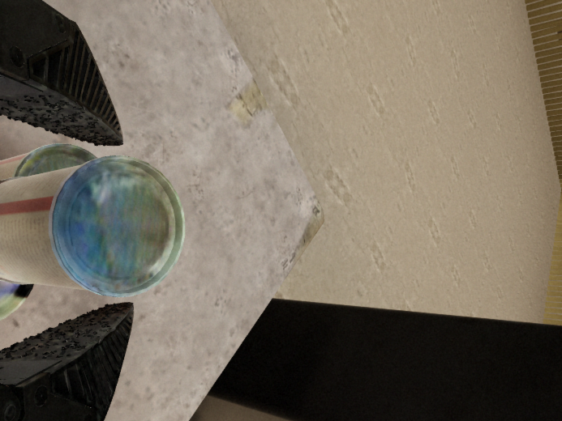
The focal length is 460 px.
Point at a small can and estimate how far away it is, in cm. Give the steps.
Pixel: (62, 240)
Edges: (92, 160), (92, 291)
Apparent size = 291 - 160 = 131 px
True size ~ 4.4 cm
Depth = focal length * true size / apparent size = 460 * 4.4 / 131 = 15.5 cm
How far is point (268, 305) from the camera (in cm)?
61.6
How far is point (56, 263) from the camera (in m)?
0.155
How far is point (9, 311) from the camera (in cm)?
21.5
